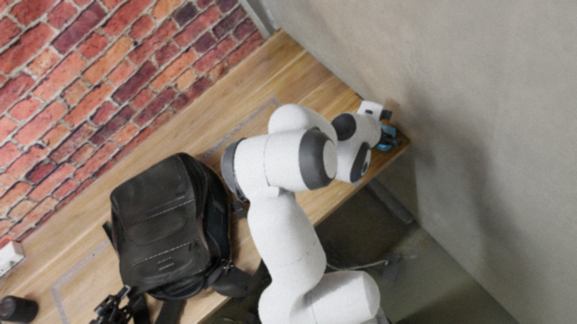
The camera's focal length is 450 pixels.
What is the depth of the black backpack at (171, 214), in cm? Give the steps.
Real span ≈ 43.0 cm
Edge pixels: (154, 164), (199, 292)
Apparent span = √((199 - 154)² + (292 - 164)²) = 136 px
Depth = focal length · real span / apparent span = 450 · 43.0 / 136 = 142.3 cm
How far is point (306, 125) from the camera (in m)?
0.851
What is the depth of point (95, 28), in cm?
140.0
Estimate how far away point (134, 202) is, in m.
1.487
